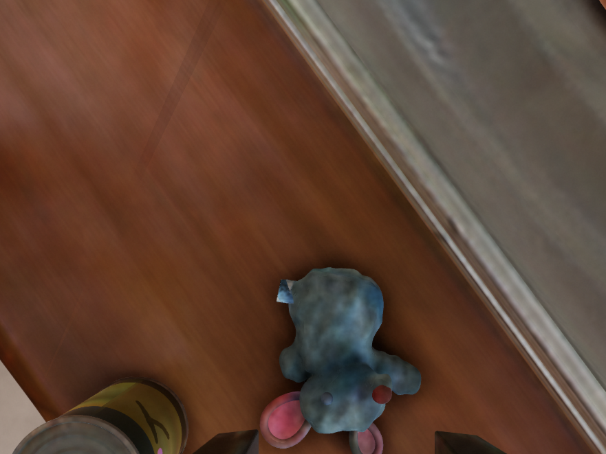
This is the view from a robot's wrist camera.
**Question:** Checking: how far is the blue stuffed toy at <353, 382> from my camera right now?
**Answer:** Close to 19.3 cm.

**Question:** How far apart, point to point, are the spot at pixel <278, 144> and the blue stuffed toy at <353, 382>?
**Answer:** They're about 10.1 cm apart.

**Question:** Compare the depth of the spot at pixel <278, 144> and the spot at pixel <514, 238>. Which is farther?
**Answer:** The more distant is the spot at pixel <278, 144>.

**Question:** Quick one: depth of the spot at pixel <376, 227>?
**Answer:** Roughly 22.4 cm from the viewpoint.

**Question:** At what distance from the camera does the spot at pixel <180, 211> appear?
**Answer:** It's about 22.5 cm away.

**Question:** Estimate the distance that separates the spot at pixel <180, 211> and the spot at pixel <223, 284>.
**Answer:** Roughly 3.5 cm in a straight line.

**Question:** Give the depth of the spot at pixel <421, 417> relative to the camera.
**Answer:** Depth: 21.8 cm.

